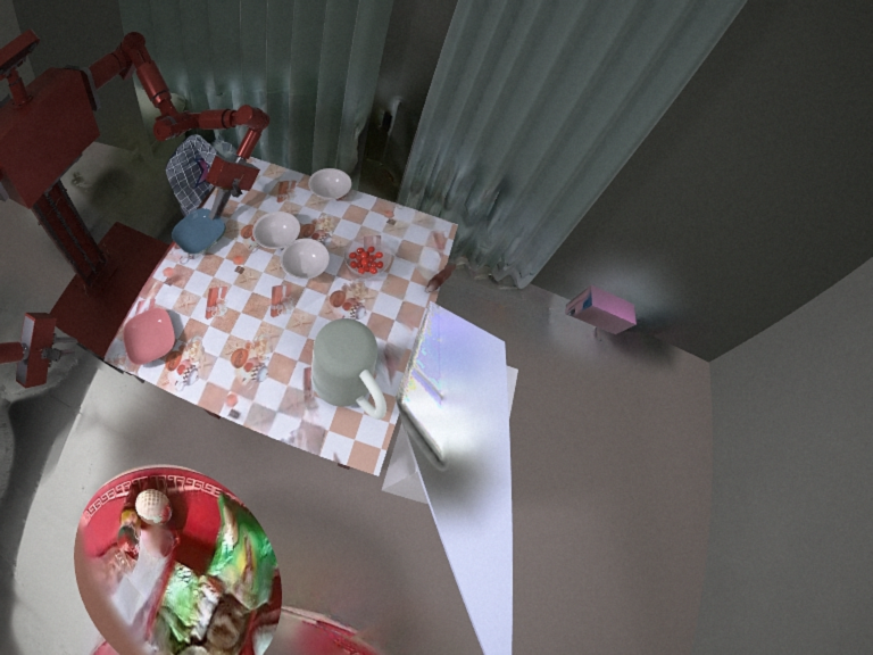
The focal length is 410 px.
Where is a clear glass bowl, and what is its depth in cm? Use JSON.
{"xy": [370, 242], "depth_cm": 115.7}
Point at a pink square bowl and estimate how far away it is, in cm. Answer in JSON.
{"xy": [156, 326], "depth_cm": 90.9}
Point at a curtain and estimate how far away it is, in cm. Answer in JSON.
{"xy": [542, 86], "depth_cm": 109.3}
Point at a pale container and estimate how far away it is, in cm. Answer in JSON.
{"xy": [350, 383], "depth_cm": 82.7}
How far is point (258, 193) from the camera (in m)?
1.176
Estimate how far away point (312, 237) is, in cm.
115.4
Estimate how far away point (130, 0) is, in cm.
97.1
